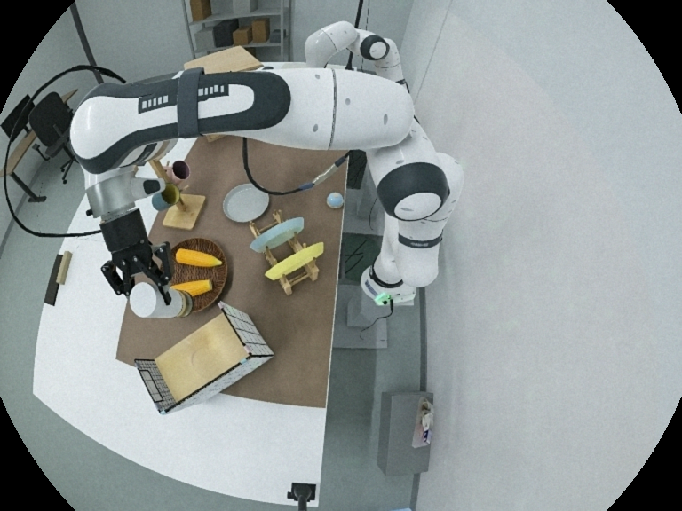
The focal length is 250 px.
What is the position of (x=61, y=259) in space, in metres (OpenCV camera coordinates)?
(-1.372, 0.020, 0.700)

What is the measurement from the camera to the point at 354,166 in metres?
2.084

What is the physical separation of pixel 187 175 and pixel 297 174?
449 millimetres

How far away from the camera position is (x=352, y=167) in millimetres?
2076

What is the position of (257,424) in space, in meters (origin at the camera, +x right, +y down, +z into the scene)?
(-0.255, 0.513, 0.624)

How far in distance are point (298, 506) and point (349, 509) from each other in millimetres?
1086

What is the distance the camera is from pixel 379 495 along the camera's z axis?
106.7 cm

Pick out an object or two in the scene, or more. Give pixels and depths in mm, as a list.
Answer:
- white cylinder bottle (139,295): 318 mm
- wooden dish rack (313,275): 790 mm
- wooden mug rack (177,218): 861 mm
- wire mesh container (218,363): 553 mm
- light blue plate (295,224): 700 mm
- gray plate (250,203): 933 mm

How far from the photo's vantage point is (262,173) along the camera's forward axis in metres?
1.007

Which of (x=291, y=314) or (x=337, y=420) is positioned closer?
(x=291, y=314)

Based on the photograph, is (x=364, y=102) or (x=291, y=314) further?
(x=291, y=314)

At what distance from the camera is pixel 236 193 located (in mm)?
945

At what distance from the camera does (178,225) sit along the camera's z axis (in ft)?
2.788

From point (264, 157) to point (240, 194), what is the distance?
0.230 meters

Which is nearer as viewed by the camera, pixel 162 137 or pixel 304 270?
pixel 162 137

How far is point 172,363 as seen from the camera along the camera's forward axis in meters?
0.530

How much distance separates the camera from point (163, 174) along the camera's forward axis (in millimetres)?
684

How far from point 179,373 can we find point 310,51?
1.053 meters
